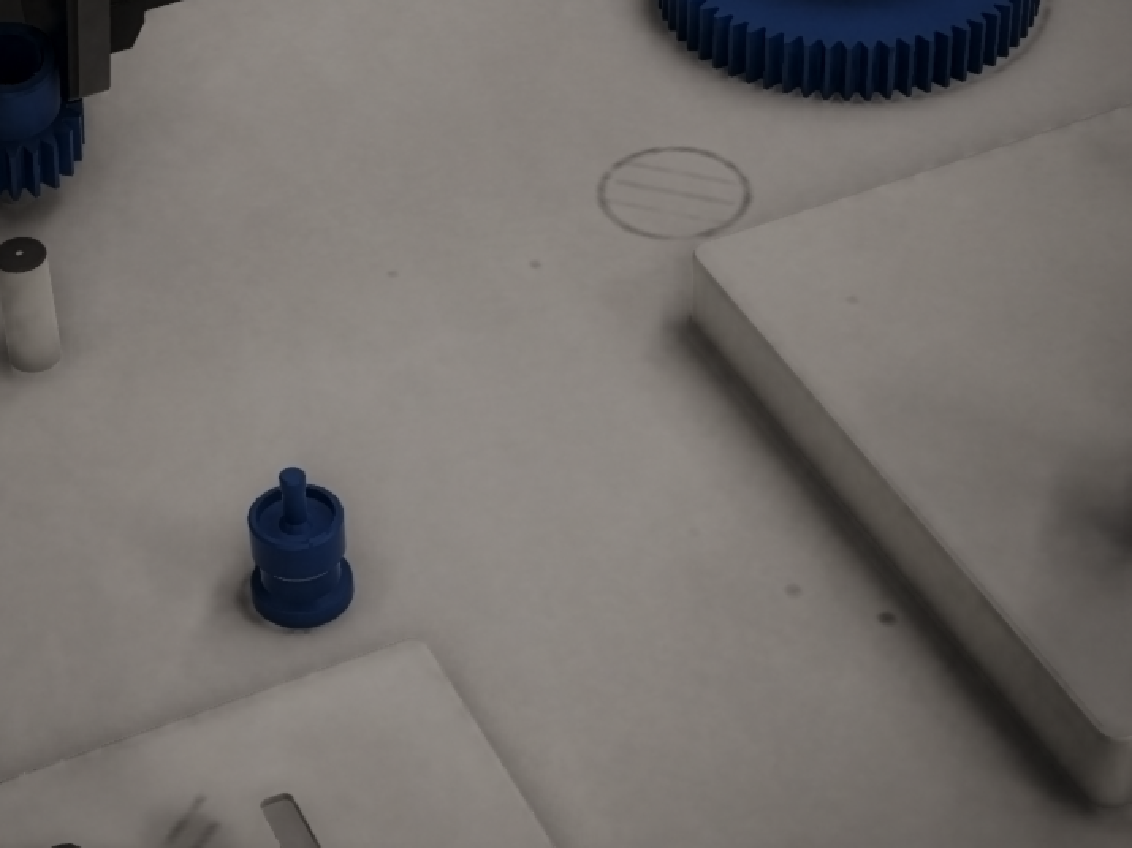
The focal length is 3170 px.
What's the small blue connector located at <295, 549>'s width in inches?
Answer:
0.5 inches
